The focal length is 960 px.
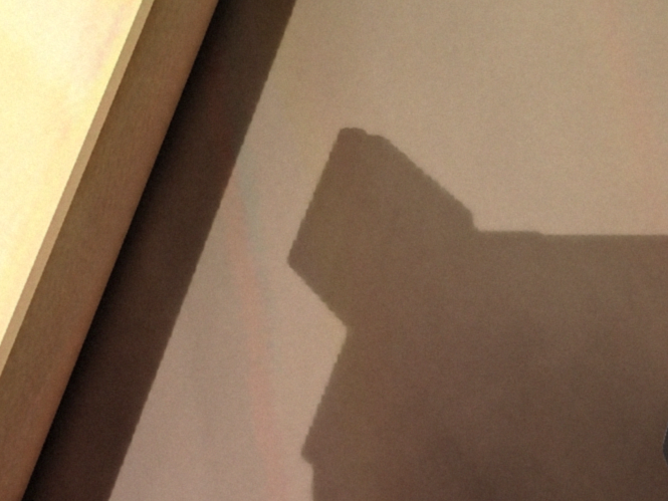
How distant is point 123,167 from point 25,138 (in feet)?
0.07

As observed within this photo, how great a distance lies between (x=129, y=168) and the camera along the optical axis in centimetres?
15.5

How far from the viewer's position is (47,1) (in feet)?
0.46

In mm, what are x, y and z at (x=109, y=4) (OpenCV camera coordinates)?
(-32, -36, 139)

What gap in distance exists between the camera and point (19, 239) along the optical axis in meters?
0.13

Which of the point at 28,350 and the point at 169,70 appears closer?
the point at 28,350

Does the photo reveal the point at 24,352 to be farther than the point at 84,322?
No

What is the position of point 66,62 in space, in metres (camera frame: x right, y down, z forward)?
(-0.038, -0.027, 0.137)

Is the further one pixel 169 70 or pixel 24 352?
pixel 169 70

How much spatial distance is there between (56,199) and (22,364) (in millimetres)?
24

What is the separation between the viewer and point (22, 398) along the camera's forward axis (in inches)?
5.52

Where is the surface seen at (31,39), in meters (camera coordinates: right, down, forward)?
(-0.043, -0.030, 0.138)

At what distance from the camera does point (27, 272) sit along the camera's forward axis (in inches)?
5.14

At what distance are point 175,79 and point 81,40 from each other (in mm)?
28

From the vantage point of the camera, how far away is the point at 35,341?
5.43 inches

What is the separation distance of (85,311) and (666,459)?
100 millimetres

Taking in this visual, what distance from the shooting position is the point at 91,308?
0.524 ft

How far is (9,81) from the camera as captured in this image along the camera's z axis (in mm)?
136

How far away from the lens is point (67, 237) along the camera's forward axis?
137 mm
